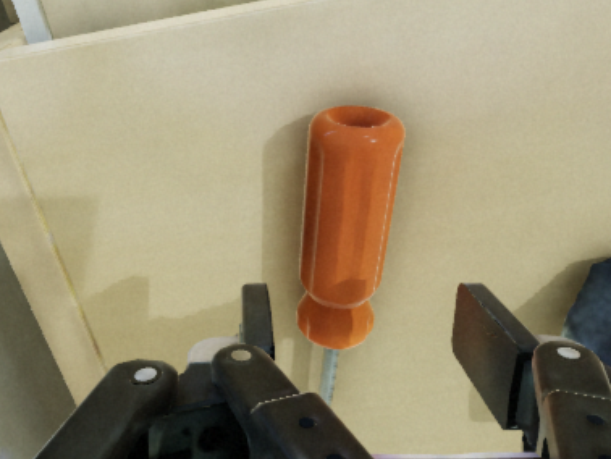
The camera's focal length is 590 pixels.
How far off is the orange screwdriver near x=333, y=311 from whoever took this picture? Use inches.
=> 8.4 in.
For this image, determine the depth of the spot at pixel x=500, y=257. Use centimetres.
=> 23.8 cm.
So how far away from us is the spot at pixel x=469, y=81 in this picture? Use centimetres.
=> 20.2 cm.
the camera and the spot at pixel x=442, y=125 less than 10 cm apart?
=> No.
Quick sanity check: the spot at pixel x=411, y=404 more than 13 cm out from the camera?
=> Yes.
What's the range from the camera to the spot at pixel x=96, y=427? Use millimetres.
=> 94 mm.
